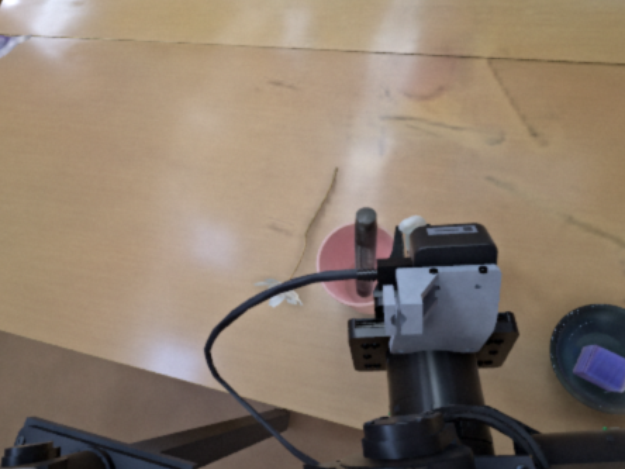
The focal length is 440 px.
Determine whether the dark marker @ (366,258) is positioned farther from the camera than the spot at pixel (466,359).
yes

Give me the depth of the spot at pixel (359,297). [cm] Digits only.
47.5

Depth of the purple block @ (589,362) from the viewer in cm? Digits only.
38.0

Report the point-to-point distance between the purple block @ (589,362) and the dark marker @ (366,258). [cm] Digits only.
20.5

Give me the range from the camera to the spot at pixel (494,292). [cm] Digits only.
22.8

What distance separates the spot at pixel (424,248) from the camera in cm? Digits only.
22.7

